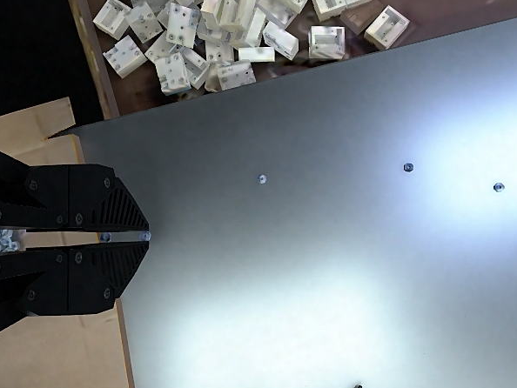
Question: How big a vertical shift, in the gripper's own frame, aims the gripper at the white block located at 125,56 in mm?
Answer: up by 189 millimeters

Question: how far is the white block located at 125,56 in front of gripper along the direction its pointing
Measure in mm.
Answer: roughly 143 millimeters

